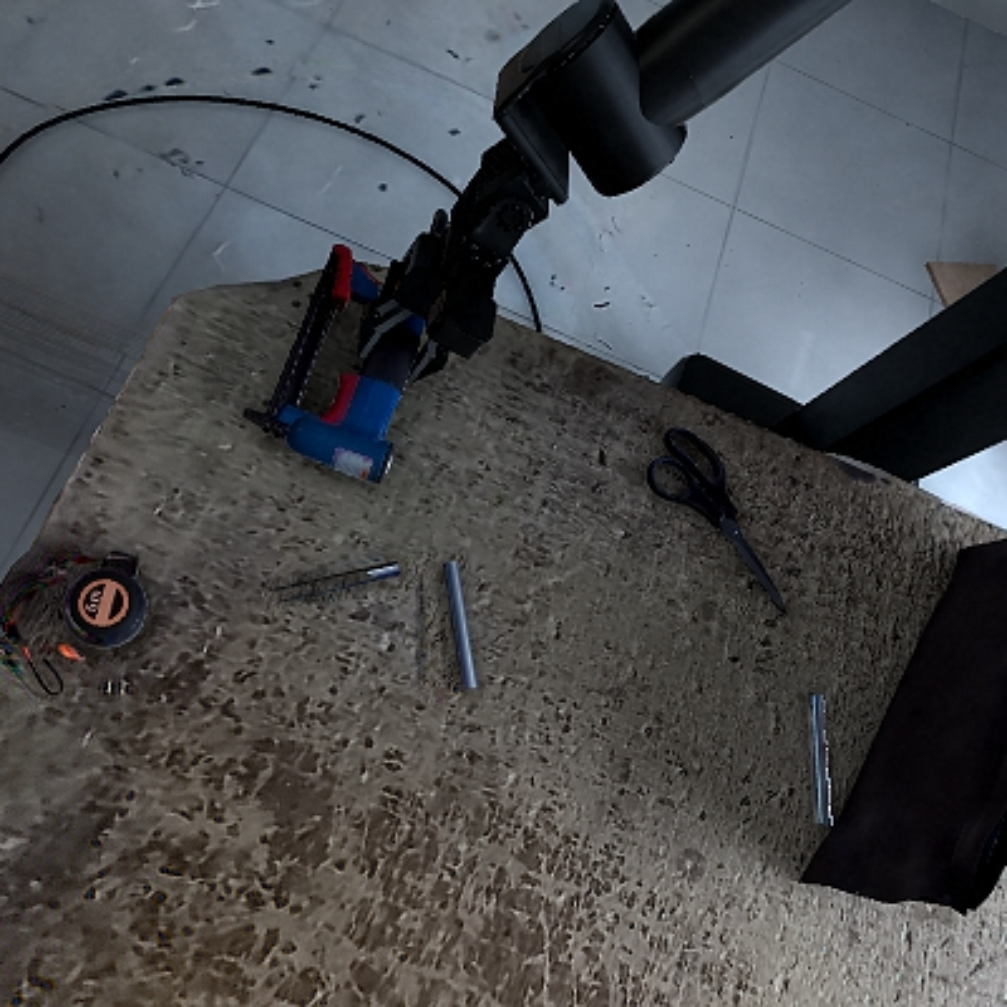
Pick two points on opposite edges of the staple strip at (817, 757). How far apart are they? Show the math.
Real size ~ 11.9 cm
Edge pixels: (814, 695), (822, 822)
Apparent size = sqrt((822 - 814)**2 + (822 - 695)**2) = 127 px
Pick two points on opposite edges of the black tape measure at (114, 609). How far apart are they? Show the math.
Real size ~ 6.5 cm
Edge pixels: (85, 574), (135, 635)
Apparent size = sqrt((135 - 85)**2 + (635 - 574)**2) = 79 px
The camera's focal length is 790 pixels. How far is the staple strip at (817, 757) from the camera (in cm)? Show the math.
Depth = focal length * real size / apparent size = 790 * 11.9 / 127 = 74.0 cm
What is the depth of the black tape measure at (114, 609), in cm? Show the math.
Depth = focal length * real size / apparent size = 790 * 6.5 / 79 = 65.0 cm
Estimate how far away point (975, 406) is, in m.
1.13
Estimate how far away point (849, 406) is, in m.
1.35
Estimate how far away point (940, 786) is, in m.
0.67
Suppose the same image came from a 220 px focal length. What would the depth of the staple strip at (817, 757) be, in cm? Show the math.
Depth = focal length * real size / apparent size = 220 * 11.9 / 127 = 20.6 cm
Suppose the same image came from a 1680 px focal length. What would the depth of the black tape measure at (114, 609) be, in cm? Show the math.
Depth = focal length * real size / apparent size = 1680 * 6.5 / 79 = 138.2 cm
